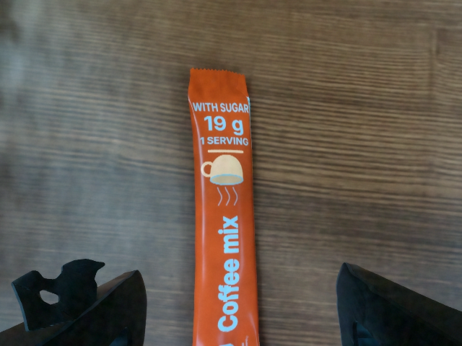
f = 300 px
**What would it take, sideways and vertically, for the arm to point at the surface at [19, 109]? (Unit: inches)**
Left by 4.4 inches, then up by 1.6 inches.

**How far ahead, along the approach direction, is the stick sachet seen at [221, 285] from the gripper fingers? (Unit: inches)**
1.7 inches.

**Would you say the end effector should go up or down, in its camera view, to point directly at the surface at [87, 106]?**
Up.

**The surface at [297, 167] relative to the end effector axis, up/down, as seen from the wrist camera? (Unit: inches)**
Up by 0.5 inches.

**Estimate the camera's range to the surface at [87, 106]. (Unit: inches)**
6.2 inches.

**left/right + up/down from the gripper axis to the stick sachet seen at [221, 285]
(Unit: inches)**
Left by 0.3 inches, then down by 1.2 inches.

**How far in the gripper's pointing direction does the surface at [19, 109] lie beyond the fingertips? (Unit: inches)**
3.5 inches.

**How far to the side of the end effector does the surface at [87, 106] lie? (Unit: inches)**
Left by 3.0 inches.

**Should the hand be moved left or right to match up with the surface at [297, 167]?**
Right.

